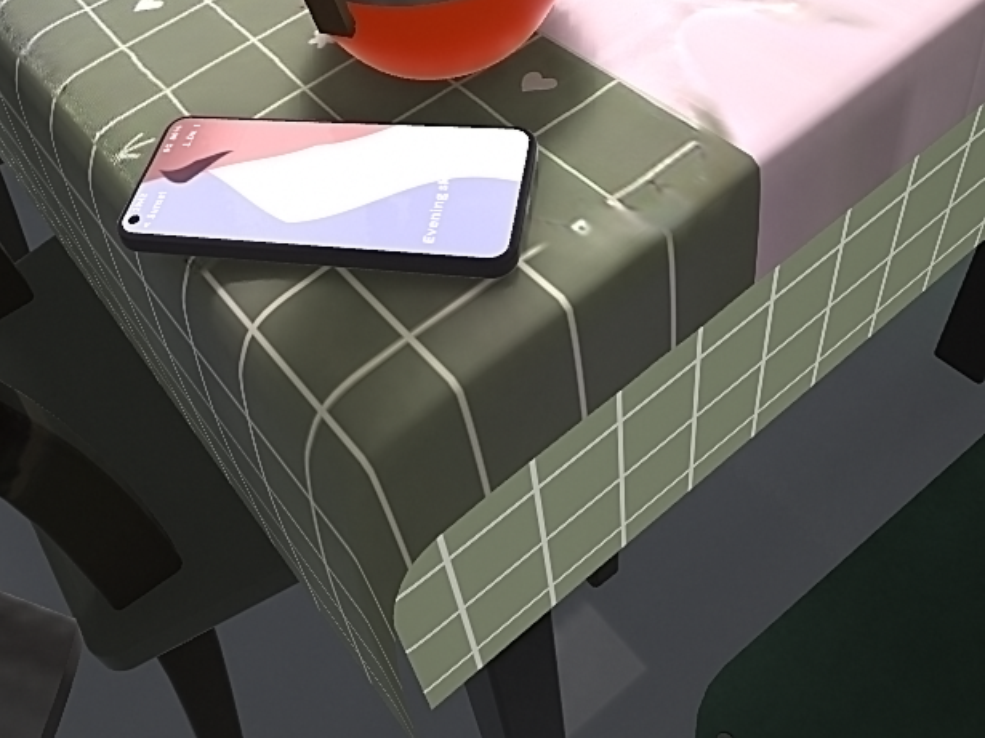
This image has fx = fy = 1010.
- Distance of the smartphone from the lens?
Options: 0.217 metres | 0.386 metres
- 0.386 metres
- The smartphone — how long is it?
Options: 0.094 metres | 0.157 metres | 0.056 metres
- 0.157 metres
